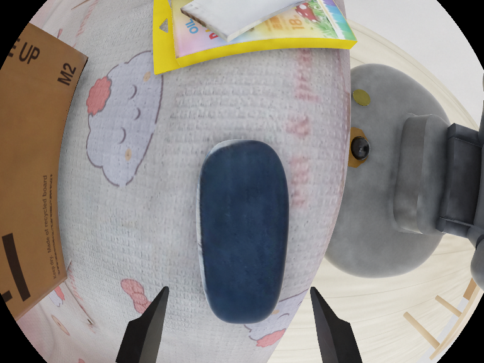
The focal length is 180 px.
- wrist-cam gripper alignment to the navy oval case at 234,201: Left 3 mm; up 45 mm.
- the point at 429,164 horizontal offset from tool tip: Right 329 mm.
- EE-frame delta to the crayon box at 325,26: Right 79 mm; up 186 mm; forward 94 mm.
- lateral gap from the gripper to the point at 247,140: Right 6 mm.
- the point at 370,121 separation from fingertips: 342 mm.
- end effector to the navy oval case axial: 27 mm.
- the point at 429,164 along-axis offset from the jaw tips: 123 mm.
